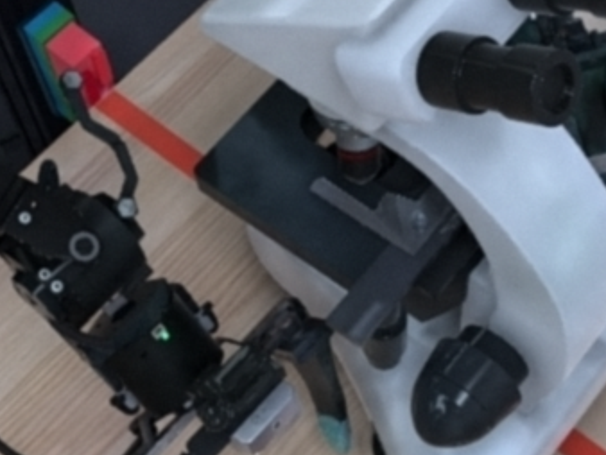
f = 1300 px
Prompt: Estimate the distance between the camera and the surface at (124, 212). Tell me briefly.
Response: 70.8 centimeters.

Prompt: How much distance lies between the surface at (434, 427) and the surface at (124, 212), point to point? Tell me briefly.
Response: ~20.3 centimeters

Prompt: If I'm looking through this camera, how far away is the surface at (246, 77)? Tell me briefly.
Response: About 98.3 centimeters.

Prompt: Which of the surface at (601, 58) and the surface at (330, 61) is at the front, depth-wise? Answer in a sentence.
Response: The surface at (330, 61) is closer to the camera.

